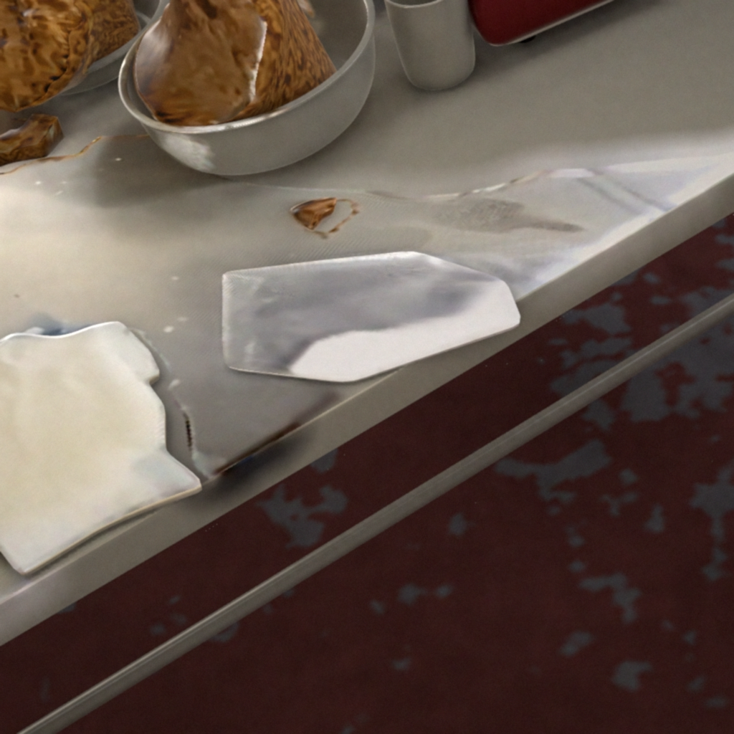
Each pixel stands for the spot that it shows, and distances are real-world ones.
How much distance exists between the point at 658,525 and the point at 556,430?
0.23m

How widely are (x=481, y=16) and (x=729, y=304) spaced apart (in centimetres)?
80.2

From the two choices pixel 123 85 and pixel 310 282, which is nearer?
pixel 310 282

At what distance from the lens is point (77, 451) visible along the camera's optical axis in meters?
1.10

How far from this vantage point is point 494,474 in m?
2.09

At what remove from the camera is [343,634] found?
1.96 meters

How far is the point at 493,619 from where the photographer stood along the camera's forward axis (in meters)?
1.92

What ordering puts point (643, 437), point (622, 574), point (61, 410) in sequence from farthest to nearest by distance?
point (643, 437) > point (622, 574) > point (61, 410)

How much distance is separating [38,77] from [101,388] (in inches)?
15.53

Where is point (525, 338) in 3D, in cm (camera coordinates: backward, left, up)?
(-226.6, -25.1, 4.5)

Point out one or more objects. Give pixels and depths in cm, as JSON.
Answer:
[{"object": "brown food scrap", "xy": [13, 145], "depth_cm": 140.9}, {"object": "translucent plastic sheet", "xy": [348, 320], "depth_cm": 114.7}]

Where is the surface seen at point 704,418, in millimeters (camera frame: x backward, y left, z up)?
(-2077, -492, -75)

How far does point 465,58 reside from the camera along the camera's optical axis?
4.348ft

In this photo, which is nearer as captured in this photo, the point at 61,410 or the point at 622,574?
the point at 61,410

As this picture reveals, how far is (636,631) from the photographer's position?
1.86m

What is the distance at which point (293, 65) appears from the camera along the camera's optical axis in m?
1.25

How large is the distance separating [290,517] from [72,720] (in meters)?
0.50

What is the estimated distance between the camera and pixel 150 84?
51.44 inches
